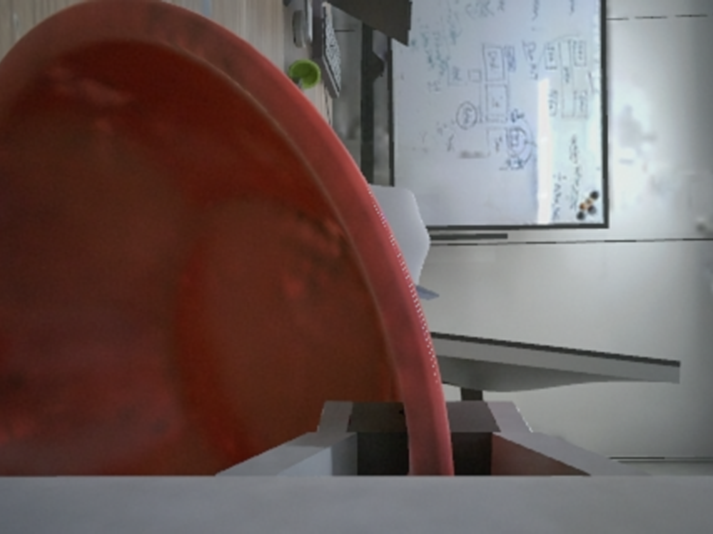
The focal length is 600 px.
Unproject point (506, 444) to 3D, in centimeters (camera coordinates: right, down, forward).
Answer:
(2.3, 2.7, 9.0)

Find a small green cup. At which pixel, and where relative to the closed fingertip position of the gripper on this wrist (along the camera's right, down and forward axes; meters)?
(298, 69), offset (-0.102, -0.338, 0.828)

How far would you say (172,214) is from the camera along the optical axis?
0.585 feet

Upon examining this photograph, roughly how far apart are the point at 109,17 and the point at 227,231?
69 millimetres

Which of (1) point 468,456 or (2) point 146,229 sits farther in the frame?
(2) point 146,229

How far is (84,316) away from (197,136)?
0.252 feet

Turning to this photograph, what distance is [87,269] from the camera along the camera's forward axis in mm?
187

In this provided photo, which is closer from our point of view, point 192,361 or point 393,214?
point 192,361

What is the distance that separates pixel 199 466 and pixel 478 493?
5.96 inches

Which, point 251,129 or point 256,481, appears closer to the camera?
point 256,481

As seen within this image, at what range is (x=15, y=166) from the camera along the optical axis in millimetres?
164

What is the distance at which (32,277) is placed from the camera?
0.602 feet

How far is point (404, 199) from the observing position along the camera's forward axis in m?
1.943

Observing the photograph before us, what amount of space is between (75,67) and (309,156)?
7.7 cm

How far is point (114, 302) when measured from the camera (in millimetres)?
192

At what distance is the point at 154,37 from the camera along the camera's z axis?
0.110 metres

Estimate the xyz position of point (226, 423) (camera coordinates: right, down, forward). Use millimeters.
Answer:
(-39, 47, 184)

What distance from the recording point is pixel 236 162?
0.506 ft
